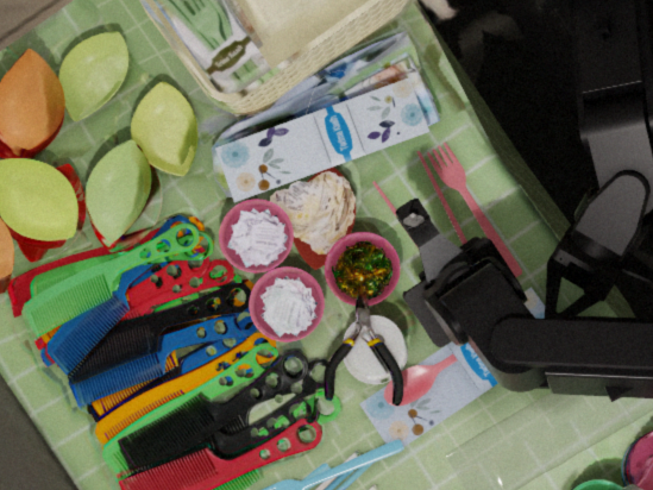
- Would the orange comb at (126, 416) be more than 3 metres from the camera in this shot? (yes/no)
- No.
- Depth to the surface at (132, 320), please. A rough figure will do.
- It's roughly 1.6 metres from the lens.
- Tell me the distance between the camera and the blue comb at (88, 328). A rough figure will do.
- Estimated at 1.6 metres.
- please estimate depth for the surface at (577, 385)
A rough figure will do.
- The surface at (577, 385) sits about 1.4 metres away.
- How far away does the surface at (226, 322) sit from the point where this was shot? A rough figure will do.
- The surface at (226, 322) sits about 1.6 metres away.
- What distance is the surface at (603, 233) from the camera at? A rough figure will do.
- Its depth is about 1.5 metres.
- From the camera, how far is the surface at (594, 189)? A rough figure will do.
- 1.5 metres, roughly.
